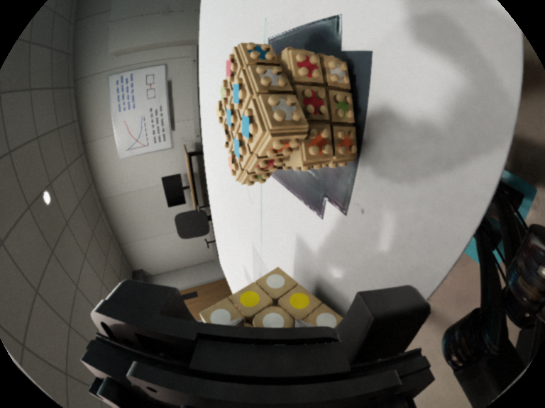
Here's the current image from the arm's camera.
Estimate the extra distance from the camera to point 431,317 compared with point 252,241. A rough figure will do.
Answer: Point 431,317 is 34 centimeters farther back.
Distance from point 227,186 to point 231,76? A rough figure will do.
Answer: The distance is about 37 centimeters.
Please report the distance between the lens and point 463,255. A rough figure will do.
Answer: About 56 centimeters.
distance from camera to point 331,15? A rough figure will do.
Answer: Around 9 centimeters.
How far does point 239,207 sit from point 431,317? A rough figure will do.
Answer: Estimated: 105 centimeters.
